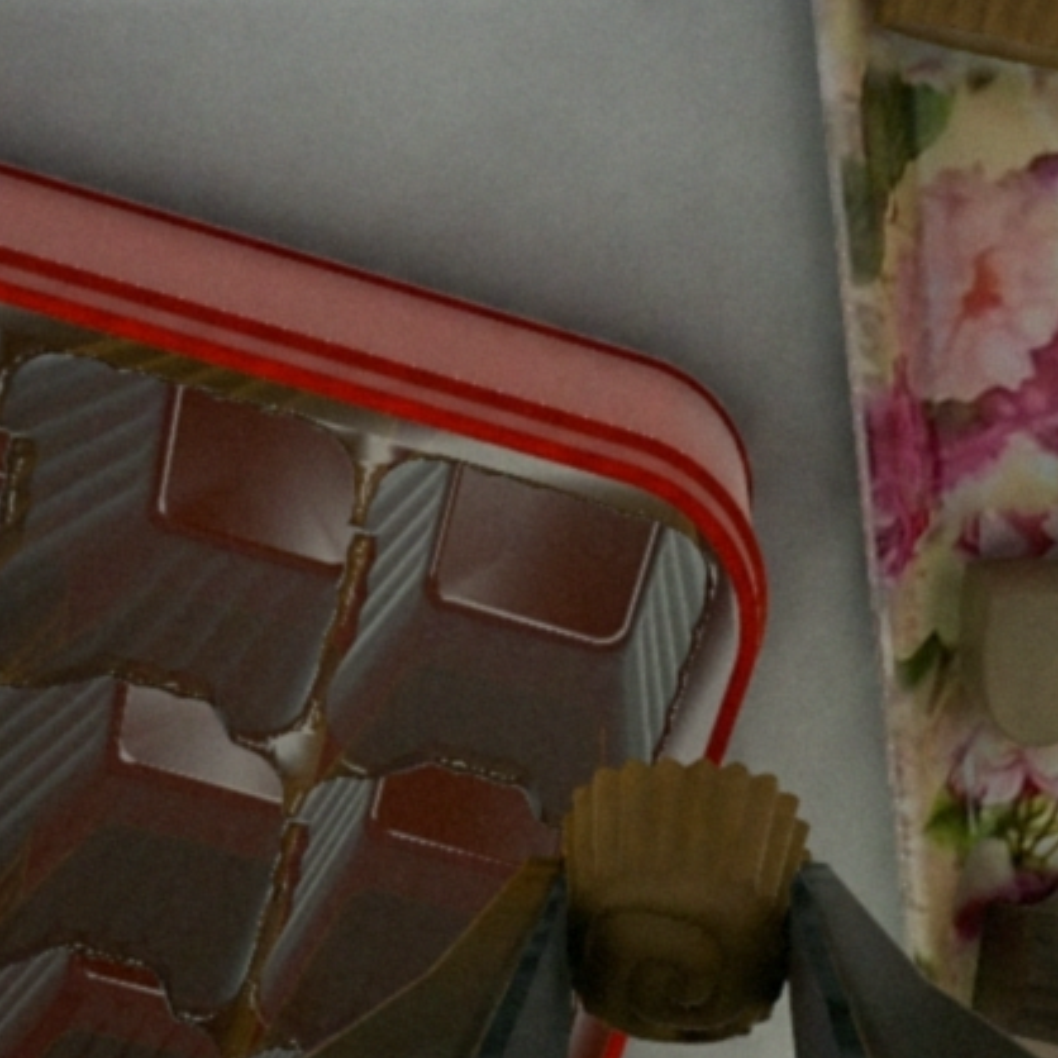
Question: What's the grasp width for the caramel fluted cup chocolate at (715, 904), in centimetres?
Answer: 2.1

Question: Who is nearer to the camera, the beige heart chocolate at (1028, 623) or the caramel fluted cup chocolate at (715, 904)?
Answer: caramel fluted cup chocolate

